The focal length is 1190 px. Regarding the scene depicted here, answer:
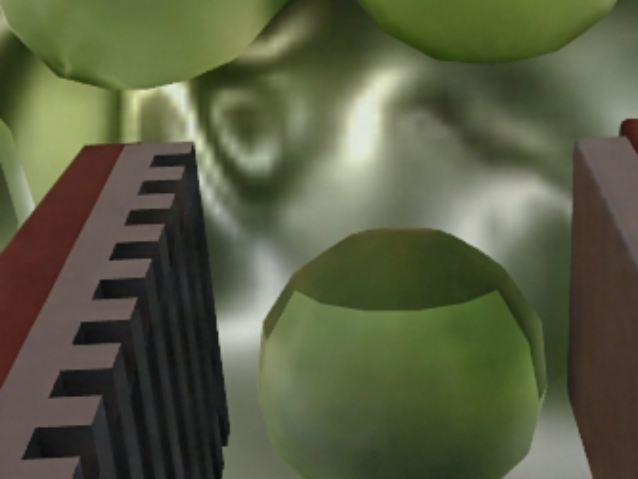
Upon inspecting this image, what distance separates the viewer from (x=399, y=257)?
8.0 cm

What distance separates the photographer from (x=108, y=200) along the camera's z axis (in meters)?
0.06

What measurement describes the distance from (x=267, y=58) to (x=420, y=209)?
17 millimetres

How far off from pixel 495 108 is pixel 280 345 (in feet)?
0.08

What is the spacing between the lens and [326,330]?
0.08 m

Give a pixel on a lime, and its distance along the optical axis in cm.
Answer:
(384, 372), 7.6 cm

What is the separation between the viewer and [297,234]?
3.46 inches

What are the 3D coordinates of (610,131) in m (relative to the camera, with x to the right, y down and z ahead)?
(0.021, -0.008, 0.086)

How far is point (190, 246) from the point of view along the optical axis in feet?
0.22

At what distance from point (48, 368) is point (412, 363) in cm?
3.3

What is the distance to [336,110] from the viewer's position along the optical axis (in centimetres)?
8.9

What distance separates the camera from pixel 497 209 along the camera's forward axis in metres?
0.09

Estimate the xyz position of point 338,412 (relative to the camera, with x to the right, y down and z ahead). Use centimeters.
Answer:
(0.1, 1.1, 7.7)

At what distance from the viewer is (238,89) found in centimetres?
9.1
